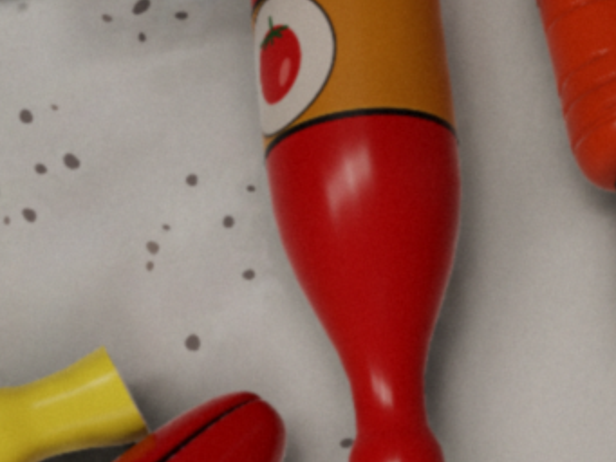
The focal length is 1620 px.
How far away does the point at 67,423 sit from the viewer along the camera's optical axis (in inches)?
10.74

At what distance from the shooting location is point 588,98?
0.956 feet

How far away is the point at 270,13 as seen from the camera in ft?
0.95

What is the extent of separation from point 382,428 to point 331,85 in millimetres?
59

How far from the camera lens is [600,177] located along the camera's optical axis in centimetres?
29.4

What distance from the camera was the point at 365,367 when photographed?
0.27 m

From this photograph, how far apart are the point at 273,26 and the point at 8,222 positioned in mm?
64

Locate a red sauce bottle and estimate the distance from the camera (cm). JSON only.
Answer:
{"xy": [374, 203], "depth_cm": 27.1}

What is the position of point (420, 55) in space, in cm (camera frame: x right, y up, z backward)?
(1.9, 3.1, -28.3)

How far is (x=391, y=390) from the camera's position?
269 mm

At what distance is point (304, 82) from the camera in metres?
0.28

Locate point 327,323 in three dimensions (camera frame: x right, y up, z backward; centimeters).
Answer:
(0.3, -1.6, -27.6)

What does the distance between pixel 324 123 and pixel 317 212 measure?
0.01 m

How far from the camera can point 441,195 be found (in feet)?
0.91
